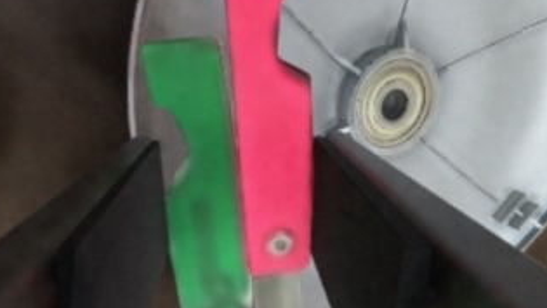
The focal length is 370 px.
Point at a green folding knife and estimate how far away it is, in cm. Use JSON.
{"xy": [195, 86], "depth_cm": 7.8}
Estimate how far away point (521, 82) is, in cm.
16.3
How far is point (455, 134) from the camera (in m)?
0.17
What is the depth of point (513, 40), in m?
0.15
